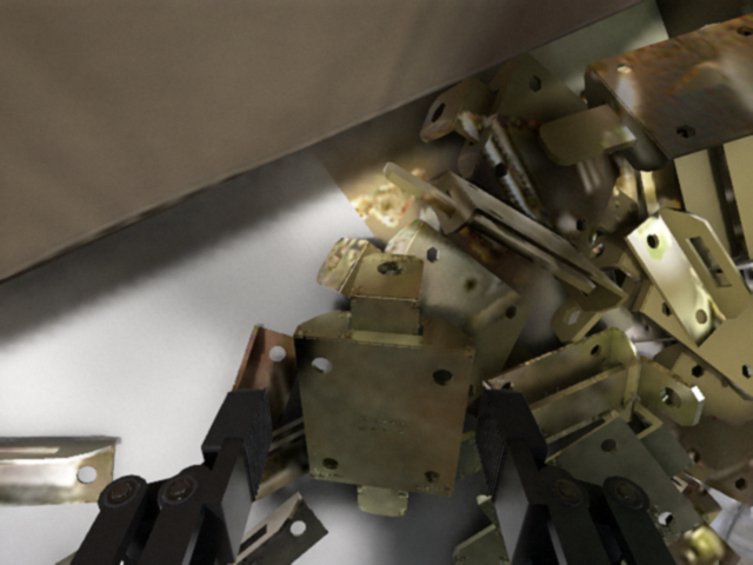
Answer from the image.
- left/right shift for the surface at (x=715, y=14) (cm): 11.7 right
- TCP correction for the metal bracket @ (x=682, y=274) (cm): 9.4 right; 1.9 up
- the metal bracket @ (x=682, y=274) forward distance from tips along the tool axis (cm): 3.7
- gap fingertips the surface at (x=468, y=143) (cm): 8.0
- the surface at (x=715, y=14) camera range (cm): 14.2
